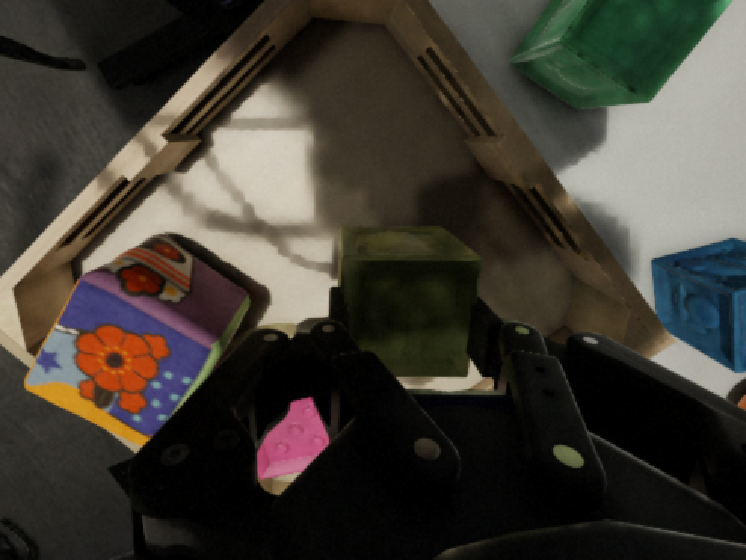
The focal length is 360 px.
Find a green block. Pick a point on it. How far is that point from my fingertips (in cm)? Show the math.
Where the fingertips would meet: pixel (400, 305), depth ≈ 16.8 cm
Green block: pixel (428, 270), depth ≈ 14.3 cm
Ahead = object depth − fingertip depth = 14.3 − 16.8 = -2.5 cm
Right of the fingertips ≈ 0.7 cm
Down from the fingertips ≈ -1.7 cm
Straight-line distance = √(ahead² + right² + down²) = √((-2.5)² + 0.7² + (-1.7)²) = 3.1 cm
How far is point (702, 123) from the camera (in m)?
0.224
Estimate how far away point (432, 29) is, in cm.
16.6
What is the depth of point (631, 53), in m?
0.169
